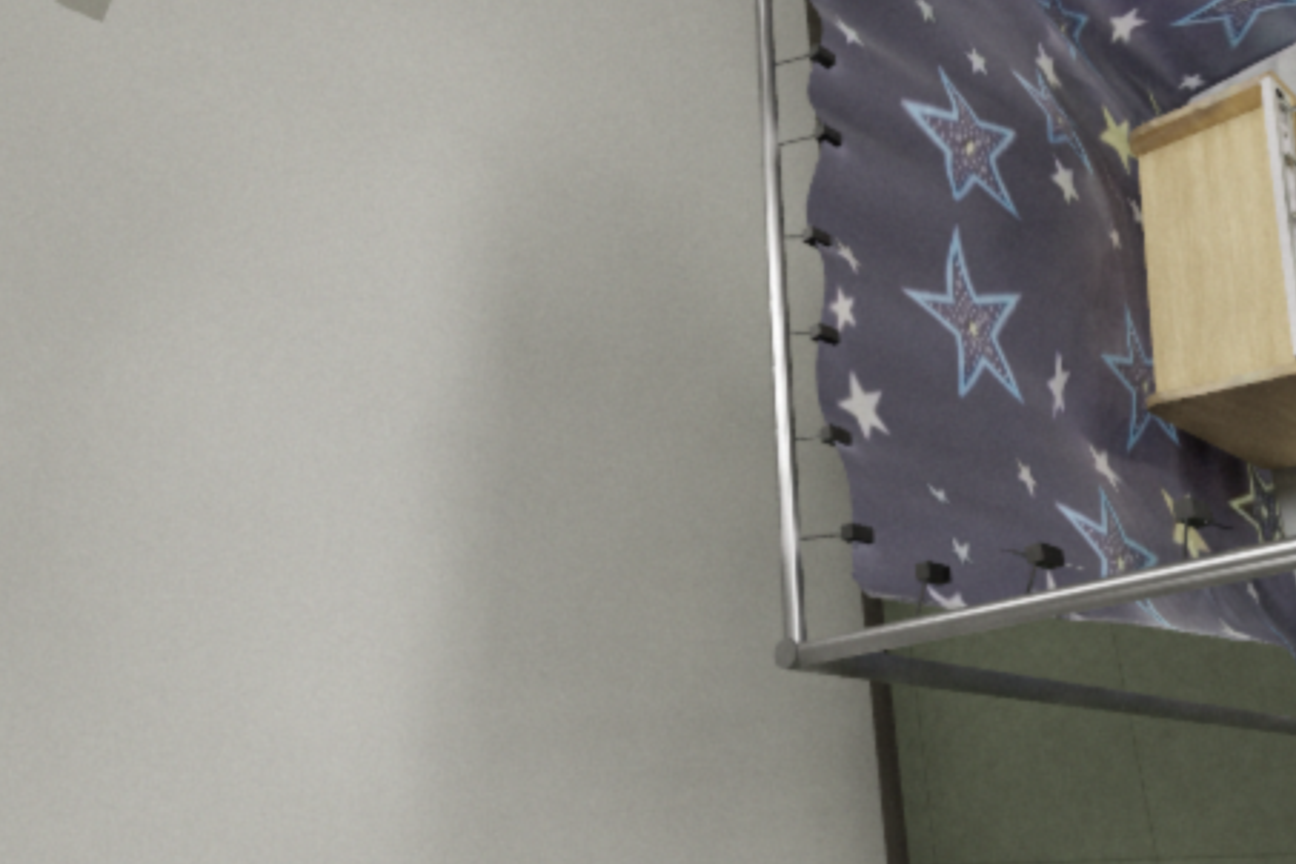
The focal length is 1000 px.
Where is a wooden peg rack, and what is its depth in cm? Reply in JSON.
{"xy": [1263, 296], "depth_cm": 122.9}
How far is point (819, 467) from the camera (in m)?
2.977
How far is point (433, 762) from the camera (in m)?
1.923
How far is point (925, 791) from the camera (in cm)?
267.7
